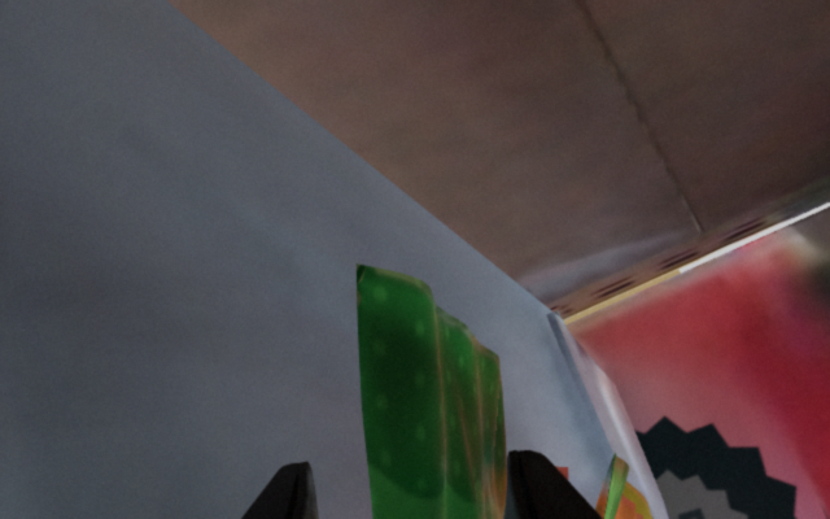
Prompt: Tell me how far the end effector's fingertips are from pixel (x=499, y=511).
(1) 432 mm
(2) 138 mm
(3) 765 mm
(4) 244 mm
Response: (2) 138 mm

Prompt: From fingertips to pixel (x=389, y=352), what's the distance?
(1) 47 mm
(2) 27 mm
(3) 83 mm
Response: (1) 47 mm

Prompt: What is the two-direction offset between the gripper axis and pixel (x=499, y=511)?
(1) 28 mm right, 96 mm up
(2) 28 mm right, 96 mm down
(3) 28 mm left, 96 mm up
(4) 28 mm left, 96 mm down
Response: (2) 28 mm right, 96 mm down

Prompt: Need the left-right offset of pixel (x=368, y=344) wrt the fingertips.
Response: 5 mm left

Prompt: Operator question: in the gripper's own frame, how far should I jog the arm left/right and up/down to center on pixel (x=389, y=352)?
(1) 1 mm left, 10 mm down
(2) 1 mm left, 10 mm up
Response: (1) 1 mm left, 10 mm down

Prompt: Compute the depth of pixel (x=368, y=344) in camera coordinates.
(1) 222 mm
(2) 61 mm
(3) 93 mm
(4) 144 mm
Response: (4) 144 mm

